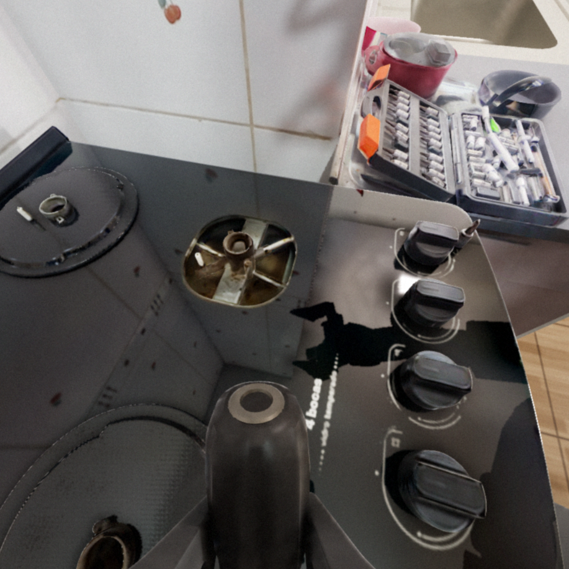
Prompt: Of the point at column 407, row 162 and the black stove knob at column 429, row 490, which one is farther from the camera?
Response: The point at column 407, row 162

Prompt: Of the point at column 553, row 177 and the point at column 223, row 448, which sits deeper in the scene?
Response: The point at column 553, row 177

Prompt: Can you tell how far the point at column 413, row 170 is from the camera?
Response: About 357 millimeters

Prompt: whats closer to the camera the point at column 385, row 352 or the point at column 452, row 0
Response: The point at column 385, row 352

